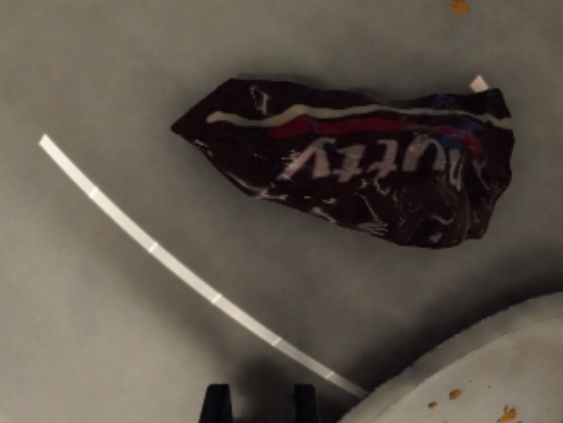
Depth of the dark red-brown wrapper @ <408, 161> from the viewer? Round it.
About 0.07 m.

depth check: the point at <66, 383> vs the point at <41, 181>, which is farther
The point at <66, 383>.

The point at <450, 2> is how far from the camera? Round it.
About 0.08 m.

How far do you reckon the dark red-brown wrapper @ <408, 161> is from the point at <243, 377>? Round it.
About 0.09 m.

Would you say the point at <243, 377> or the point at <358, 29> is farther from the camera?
The point at <243, 377>.

